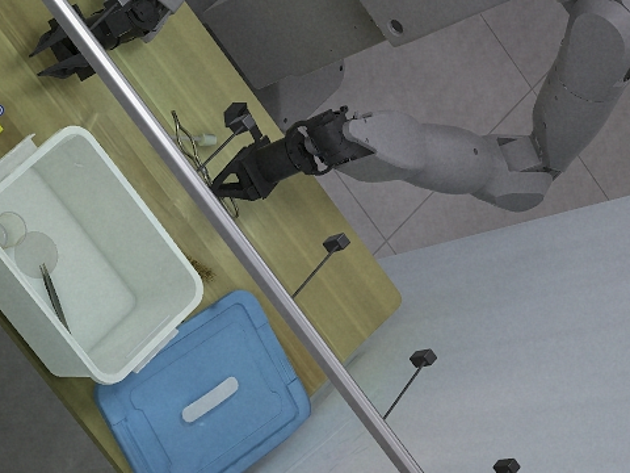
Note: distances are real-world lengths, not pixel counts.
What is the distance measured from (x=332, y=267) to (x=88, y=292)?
462 mm

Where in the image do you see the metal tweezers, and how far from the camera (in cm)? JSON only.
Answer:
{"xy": [55, 300], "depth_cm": 273.2}

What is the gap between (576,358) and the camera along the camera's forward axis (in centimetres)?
247.7

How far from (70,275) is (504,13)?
1.871m

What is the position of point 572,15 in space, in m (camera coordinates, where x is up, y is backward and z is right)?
(0.317, -2.590, 0.369)

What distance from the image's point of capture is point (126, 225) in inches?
106.44

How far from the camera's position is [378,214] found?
13.230 ft

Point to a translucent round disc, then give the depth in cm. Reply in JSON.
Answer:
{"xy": [29, 251], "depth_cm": 273.2}

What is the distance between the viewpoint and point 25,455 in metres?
3.477

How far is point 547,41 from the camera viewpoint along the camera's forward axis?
439.6 cm

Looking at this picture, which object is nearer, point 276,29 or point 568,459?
point 568,459

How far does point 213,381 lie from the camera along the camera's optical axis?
9.395ft

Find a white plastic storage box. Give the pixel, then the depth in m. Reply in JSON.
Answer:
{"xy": [100, 275], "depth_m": 2.792}

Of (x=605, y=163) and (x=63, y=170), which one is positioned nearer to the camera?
(x=63, y=170)

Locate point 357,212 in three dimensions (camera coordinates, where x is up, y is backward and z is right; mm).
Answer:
(54, -4002, 94)

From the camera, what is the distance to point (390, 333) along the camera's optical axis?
10.009ft

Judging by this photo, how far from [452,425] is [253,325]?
49.1 cm

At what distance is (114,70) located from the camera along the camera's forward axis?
1726mm

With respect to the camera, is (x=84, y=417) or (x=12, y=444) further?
(x=12, y=444)

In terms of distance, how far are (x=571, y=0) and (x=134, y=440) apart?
0.934 m
